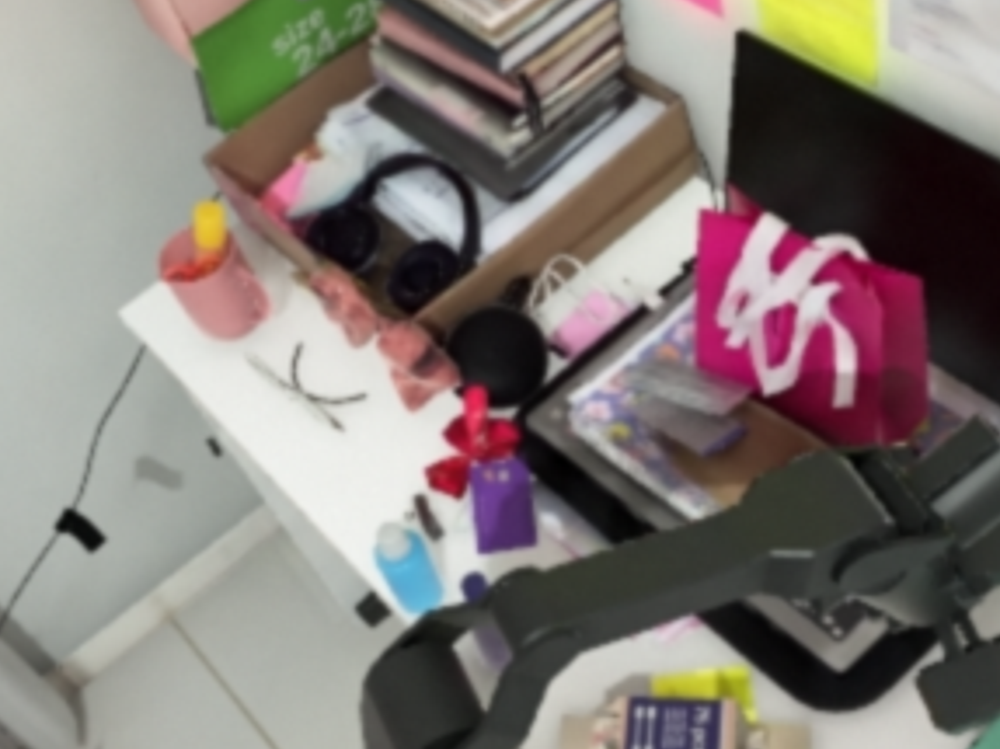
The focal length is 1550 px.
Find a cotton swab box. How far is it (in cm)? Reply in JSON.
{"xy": [695, 740], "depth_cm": 111.8}
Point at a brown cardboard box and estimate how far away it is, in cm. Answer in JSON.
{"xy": [608, 217], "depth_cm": 147.5}
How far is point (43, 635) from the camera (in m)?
2.152
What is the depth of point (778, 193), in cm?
132.7
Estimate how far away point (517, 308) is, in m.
1.430
